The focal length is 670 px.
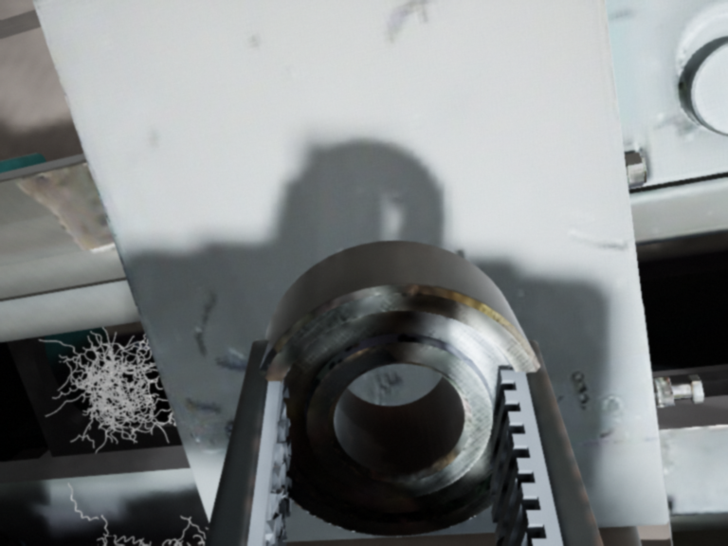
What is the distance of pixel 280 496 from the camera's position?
10.2 cm

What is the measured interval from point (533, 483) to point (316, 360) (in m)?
0.038

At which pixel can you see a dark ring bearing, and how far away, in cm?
[363, 477], 11.6 cm

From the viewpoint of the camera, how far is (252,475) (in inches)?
3.77

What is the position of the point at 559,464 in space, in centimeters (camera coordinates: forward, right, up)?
(9.7, 2.8, -2.8)

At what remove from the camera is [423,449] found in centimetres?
12.2

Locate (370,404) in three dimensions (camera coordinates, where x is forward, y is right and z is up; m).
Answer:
(0.136, 0.001, -0.026)

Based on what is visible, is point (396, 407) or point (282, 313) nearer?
point (282, 313)

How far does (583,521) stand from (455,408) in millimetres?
35

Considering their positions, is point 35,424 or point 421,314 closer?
point 421,314

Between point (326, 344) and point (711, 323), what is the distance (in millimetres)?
474

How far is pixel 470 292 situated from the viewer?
0.107 meters

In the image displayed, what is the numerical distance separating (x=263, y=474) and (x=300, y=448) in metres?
0.020

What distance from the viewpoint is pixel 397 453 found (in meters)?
0.123

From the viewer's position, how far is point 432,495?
12.1 centimetres

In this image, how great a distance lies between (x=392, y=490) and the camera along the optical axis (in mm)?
117

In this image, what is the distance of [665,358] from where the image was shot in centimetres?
46.6

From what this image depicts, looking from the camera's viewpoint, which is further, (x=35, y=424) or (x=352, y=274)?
(x=35, y=424)
